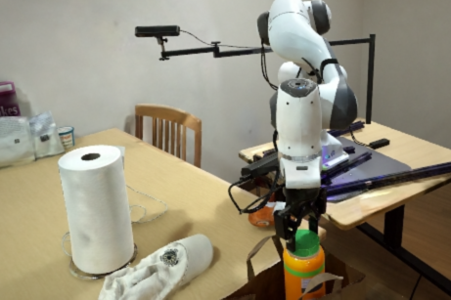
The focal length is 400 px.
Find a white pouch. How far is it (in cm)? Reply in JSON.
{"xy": [13, 138], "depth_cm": 156.2}
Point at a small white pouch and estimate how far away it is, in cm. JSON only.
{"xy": [43, 146], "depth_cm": 163.5}
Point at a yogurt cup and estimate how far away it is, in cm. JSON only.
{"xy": [69, 137], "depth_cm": 173.7}
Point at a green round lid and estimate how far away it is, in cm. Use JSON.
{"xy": [303, 239], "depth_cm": 84.9}
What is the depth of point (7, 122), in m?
1.553
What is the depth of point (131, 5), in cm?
197.3
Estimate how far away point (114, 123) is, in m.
2.019
